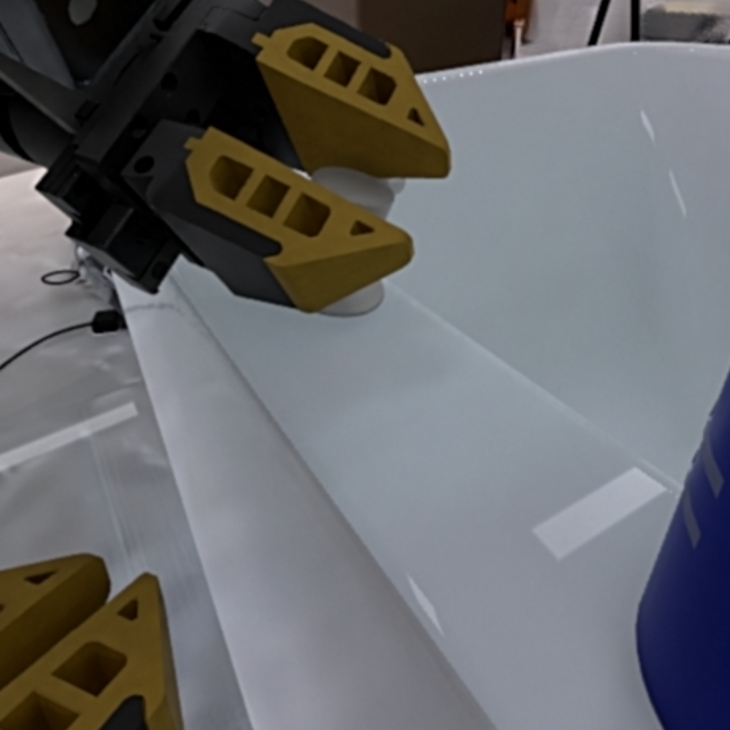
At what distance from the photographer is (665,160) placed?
65.9 centimetres

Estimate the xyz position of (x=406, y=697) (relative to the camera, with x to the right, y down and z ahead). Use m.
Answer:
(0.007, 0.063, 0.131)

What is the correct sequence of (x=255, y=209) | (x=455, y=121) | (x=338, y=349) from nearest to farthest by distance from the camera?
1. (x=255, y=209)
2. (x=338, y=349)
3. (x=455, y=121)

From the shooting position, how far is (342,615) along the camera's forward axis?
153 mm

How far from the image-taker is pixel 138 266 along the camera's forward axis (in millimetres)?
163

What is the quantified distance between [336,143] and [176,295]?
0.089m

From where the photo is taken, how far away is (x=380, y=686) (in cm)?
14.5

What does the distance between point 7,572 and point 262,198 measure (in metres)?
0.104

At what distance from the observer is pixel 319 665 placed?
20.4cm

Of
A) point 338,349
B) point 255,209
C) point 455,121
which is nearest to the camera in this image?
point 255,209

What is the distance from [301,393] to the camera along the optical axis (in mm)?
152

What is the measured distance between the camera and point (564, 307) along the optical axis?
606mm

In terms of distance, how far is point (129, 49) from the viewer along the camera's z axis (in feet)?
0.458

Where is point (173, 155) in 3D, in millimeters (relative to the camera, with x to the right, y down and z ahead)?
(-51, -58, 129)

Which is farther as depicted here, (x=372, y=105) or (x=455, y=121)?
(x=455, y=121)

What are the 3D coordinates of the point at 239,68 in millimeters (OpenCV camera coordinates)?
(-39, -93, 144)

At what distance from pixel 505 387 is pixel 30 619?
122 millimetres

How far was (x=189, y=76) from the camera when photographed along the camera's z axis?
14.1 centimetres

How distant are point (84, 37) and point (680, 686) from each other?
153 mm

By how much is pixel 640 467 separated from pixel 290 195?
0.105 meters

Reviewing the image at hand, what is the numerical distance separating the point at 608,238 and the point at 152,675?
656 mm
